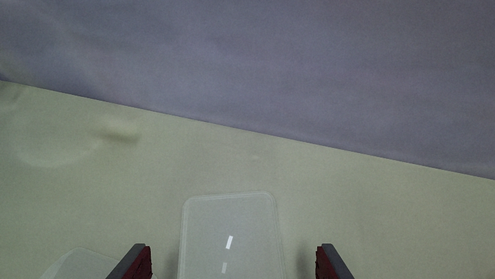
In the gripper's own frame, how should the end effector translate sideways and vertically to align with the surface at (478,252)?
170 mm to the right; 29 mm down.

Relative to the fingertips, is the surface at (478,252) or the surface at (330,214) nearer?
The surface at (330,214).

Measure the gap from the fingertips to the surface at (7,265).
165 mm.

